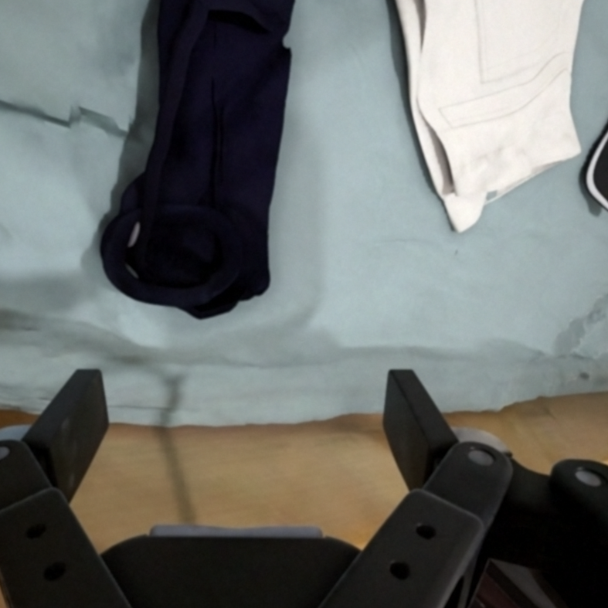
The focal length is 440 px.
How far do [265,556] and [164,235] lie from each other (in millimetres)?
265

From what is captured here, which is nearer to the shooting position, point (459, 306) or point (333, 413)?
point (333, 413)

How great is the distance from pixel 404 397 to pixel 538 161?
46.6 centimetres

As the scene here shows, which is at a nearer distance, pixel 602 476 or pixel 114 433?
pixel 602 476

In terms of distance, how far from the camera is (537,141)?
490 mm

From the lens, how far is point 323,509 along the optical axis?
0.380 meters

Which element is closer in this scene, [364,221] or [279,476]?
[279,476]

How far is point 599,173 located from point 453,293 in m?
0.255

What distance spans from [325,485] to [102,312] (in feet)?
0.826

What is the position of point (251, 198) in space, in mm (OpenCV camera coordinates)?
(-39, -76, 320)

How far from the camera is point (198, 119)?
0.273 metres

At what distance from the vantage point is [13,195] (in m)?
0.263

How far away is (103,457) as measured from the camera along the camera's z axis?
337 millimetres

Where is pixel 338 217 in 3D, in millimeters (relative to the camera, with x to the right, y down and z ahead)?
(30, -79, 415)

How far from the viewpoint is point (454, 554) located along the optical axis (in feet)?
0.219

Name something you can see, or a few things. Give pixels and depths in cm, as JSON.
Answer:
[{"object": "dark navy garment", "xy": [200, 140], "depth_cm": 27.8}]

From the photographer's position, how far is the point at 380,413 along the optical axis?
58.2cm

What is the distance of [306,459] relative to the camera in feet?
1.426
